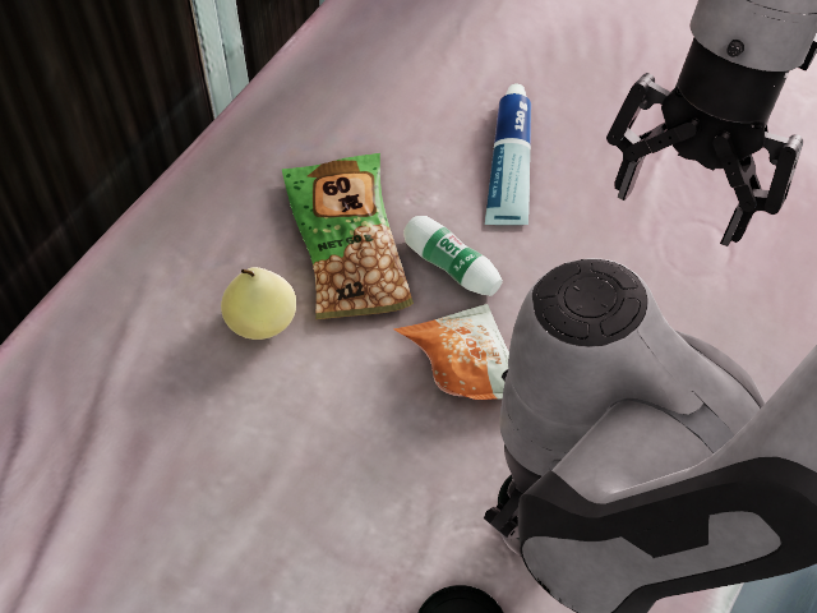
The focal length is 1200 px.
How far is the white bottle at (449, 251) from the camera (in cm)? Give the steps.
True size ≈ 3.4 cm
Edge pixels: (439, 266), (458, 240)
Size in the image = √((458 − 439)² + (266 − 240)²) = 32 px
Depth = focal length × true size / size in the image = 1200 × 3.4 / 32 = 127.5 cm
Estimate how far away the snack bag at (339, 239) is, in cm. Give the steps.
True size ≈ 9.0 cm
Edge pixels: (306, 247), (390, 228)
Size in the image = √((390 − 306)² + (247 − 228)²) = 86 px
Depth = focal length × true size / size in the image = 1200 × 9.0 / 86 = 125.6 cm
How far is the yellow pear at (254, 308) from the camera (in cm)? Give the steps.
True size ≈ 7.0 cm
Edge pixels: (234, 331), (282, 278)
Size in the image = √((282 − 234)² + (331 − 278)²) = 72 px
Depth = focal length × true size / size in the image = 1200 × 7.0 / 72 = 116.7 cm
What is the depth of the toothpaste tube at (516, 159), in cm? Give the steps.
True size ≈ 4.0 cm
Edge pixels: (493, 158), (529, 160)
Size in the image = √((529 − 493)² + (160 − 158)²) = 36 px
Depth = focal length × true size / size in the image = 1200 × 4.0 / 36 = 133.3 cm
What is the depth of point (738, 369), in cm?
75.5
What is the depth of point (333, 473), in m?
1.143
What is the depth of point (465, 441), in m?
1.160
